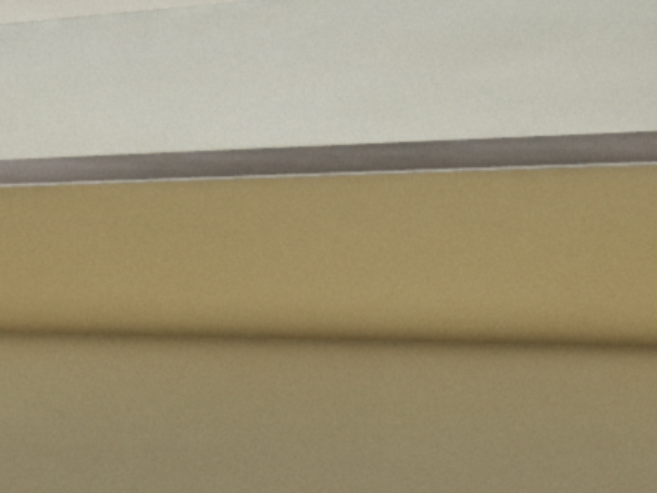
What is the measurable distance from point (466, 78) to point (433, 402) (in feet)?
0.39

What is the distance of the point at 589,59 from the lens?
241mm

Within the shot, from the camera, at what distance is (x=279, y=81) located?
247 millimetres

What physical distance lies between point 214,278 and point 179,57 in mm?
97

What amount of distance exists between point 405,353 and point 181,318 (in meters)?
0.10

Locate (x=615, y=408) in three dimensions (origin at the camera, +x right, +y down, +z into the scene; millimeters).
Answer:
(88, 50, 217)

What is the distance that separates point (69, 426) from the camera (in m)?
0.20

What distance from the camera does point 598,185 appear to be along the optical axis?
0.839 ft

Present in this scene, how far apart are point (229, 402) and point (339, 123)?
0.12 metres

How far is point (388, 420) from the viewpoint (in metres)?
0.21

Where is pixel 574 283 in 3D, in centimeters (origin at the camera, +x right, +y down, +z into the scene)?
(9.4, 1.3, 26.4)

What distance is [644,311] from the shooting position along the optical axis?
265mm

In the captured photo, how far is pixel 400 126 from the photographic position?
0.25 m

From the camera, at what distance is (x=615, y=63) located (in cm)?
24.1

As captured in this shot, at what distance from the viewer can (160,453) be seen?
18.4cm

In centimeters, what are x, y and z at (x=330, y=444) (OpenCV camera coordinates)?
(-0.1, 5.8, 19.1)
